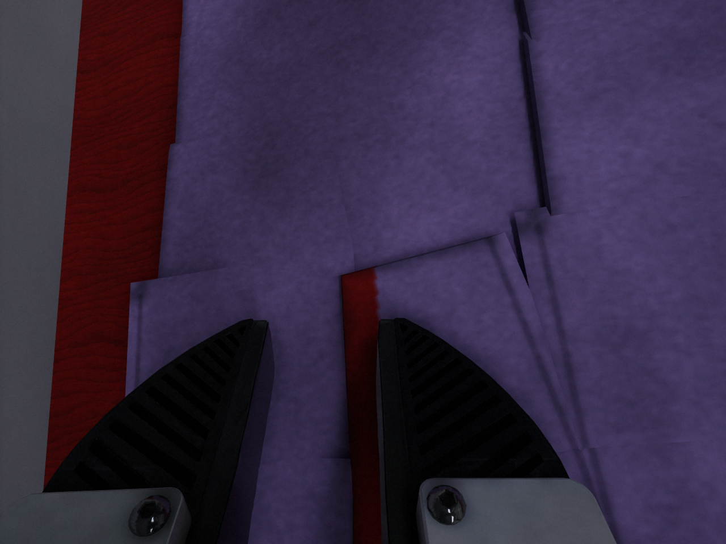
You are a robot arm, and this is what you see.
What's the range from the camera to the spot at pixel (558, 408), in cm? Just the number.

12.5

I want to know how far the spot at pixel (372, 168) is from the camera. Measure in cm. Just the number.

16.8

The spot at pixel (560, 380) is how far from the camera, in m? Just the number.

0.127

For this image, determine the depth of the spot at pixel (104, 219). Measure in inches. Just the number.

8.3

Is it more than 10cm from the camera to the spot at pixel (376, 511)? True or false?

True.

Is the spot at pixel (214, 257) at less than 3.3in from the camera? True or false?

False.

